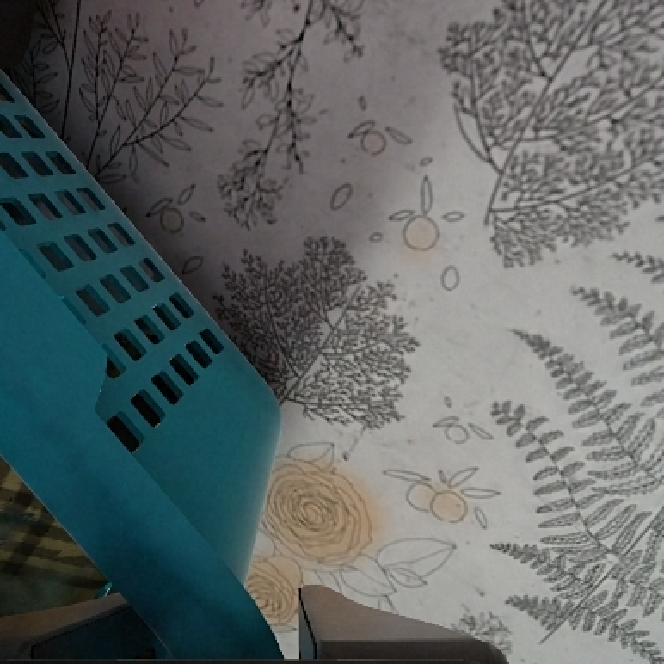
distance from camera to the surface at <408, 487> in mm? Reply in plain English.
220 mm, roughly.
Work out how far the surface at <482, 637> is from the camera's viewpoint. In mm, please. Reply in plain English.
Looks like 233 mm.
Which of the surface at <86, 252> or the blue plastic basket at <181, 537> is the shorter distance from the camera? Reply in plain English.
It looks like the blue plastic basket at <181, 537> is nearer.
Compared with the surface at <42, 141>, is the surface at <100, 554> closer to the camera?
yes
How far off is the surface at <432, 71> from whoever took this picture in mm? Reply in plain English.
Roughly 172 mm from the viewpoint.
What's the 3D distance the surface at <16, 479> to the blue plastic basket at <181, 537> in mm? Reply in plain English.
I get 68 mm.
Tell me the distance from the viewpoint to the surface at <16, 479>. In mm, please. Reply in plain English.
Approximately 162 mm.
